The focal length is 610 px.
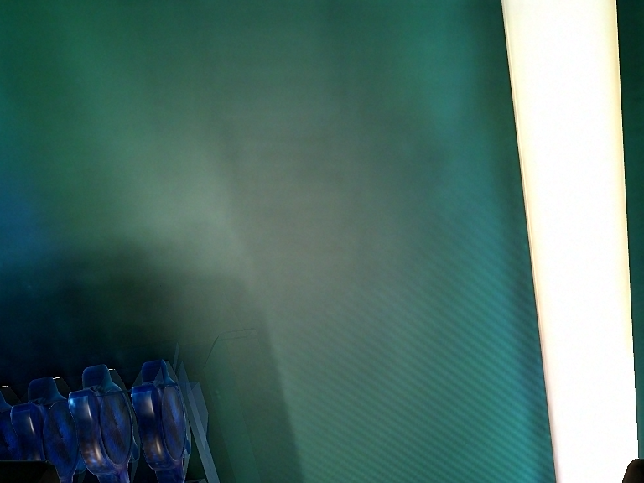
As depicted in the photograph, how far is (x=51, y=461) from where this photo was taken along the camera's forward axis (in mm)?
219

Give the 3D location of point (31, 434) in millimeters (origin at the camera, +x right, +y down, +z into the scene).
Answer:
(-102, 68, 213)

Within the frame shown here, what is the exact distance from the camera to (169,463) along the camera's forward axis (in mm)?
216

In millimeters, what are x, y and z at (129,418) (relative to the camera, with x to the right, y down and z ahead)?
(-76, 70, 241)

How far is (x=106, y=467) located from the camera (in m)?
0.21

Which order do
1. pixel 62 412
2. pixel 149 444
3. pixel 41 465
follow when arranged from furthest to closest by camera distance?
1. pixel 62 412
2. pixel 149 444
3. pixel 41 465

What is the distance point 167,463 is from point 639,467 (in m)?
0.20

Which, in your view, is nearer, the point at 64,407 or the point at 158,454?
the point at 158,454

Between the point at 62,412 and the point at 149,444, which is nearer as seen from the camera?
the point at 149,444

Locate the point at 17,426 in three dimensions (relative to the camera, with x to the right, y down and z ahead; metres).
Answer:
(-0.106, 0.065, 0.212)

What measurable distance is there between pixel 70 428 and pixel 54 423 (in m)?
0.01

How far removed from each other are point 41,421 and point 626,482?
0.701 feet

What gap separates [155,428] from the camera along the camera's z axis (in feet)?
0.69

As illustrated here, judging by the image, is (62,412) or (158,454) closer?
(158,454)

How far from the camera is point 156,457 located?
213 mm

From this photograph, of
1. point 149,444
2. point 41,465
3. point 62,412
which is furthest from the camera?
point 62,412

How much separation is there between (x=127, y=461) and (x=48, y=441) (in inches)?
1.18

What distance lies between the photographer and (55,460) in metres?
0.22

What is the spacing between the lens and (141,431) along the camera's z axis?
0.21m

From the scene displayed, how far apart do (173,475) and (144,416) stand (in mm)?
28

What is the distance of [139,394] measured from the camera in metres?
0.21

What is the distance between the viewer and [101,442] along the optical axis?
212mm

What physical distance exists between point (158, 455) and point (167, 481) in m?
0.02
